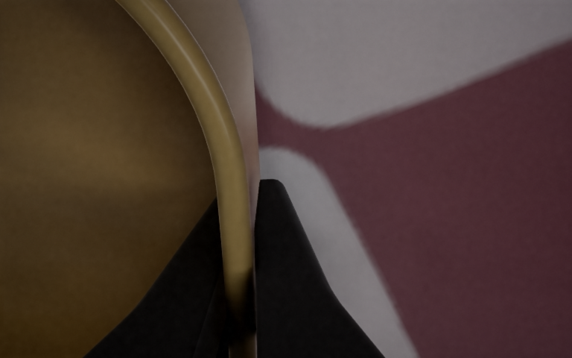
Query: What's nearer the camera in this picture, the point at (x=374, y=4) or the point at (x=318, y=284)?
Result: point at (x=318, y=284)
Query: What is the distance between the camera and the point at (x=245, y=210) in metres? Leave out the unit.
Result: 0.064
Query: Which of the point at (x=262, y=63) and the point at (x=169, y=265) is at the greater distance from the camera?
Result: point at (x=262, y=63)
